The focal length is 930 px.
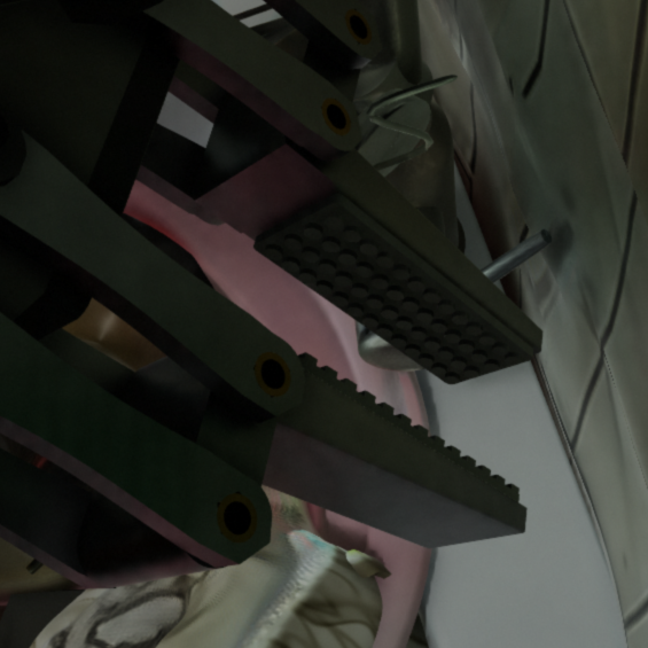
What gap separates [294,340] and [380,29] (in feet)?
0.548

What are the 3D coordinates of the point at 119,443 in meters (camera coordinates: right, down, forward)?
(-0.022, 0.013, 0.104)

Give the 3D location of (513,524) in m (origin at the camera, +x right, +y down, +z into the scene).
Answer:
(0.033, 0.035, 0.156)

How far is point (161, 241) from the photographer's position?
466mm

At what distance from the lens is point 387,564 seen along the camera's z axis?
1.185 ft

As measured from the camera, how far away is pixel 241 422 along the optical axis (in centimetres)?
12.2

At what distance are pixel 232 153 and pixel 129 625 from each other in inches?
10.89

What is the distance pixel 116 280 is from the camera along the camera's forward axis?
11.0 centimetres

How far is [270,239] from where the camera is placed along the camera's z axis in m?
0.161

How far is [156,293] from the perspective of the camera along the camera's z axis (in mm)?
113

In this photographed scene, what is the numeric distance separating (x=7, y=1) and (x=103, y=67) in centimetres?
3.1

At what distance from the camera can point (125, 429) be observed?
0.105 metres

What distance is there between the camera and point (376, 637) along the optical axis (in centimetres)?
35.2

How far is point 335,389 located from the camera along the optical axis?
13.6 centimetres

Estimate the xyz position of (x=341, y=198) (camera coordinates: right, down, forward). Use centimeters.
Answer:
(0.3, -2.0, 15.0)

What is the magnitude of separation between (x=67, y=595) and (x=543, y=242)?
34.9 cm
